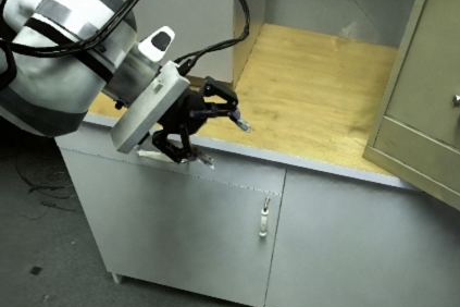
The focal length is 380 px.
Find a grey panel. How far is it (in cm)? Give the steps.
Location: (148, 235)
Edges: (83, 211), (272, 251)
Size in pixels = √((272 - 83)² + (251 - 211)²) = 193 px
Real size ≈ 60.7 cm
Distance from the camera = focal length × real size / size in pixels = 380 × 60.7 / 193 = 119.5 cm
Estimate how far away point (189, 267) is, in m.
1.311
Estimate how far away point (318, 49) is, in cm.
122.8
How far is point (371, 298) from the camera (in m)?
1.217
